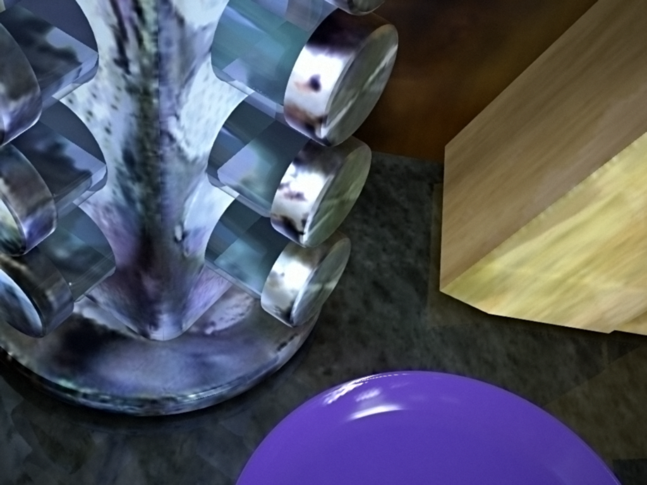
what is distance between pixel (623, 213) and pixel (19, 65)
(in millimetres)
262 mm

Now determine: pixel (145, 72) or pixel (616, 182), which is farther from the camera?
pixel (616, 182)

300 mm: is pixel (231, 350) farther than that from the camera?
yes

Between pixel (145, 72) and pixel (616, 182), what's the distance in millimetres?
208 mm

What's the depth of pixel (623, 213) in this frame in millimetres?
398 mm

